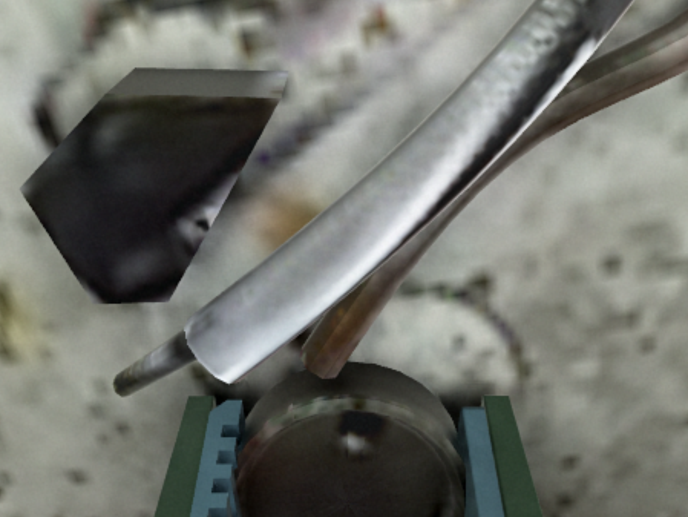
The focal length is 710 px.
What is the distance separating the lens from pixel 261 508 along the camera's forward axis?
0.311 feet

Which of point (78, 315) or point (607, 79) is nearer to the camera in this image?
point (607, 79)

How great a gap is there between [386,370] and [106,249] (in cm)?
4.1

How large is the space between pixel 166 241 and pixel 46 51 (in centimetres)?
2.6

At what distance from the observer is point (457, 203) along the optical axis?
0.08 m

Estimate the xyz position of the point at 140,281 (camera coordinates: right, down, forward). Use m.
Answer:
(-0.023, 0.003, 0.080)

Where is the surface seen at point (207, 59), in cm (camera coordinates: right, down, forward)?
(-1.5, -2.2, 8.0)

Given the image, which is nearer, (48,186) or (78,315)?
(48,186)

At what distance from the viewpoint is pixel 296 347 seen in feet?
0.32

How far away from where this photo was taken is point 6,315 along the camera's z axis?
0.10 m

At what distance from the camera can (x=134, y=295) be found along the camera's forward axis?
8.0 cm

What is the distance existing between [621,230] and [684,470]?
4.3cm

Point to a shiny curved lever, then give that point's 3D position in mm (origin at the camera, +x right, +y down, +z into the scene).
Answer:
[527, 52], at (16, -18, 61)

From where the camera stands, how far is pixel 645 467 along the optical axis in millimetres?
107

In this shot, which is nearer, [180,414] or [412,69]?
[412,69]

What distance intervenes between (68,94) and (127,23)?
0.037 ft

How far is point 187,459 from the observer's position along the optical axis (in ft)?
0.29

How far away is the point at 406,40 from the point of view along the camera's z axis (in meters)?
0.08
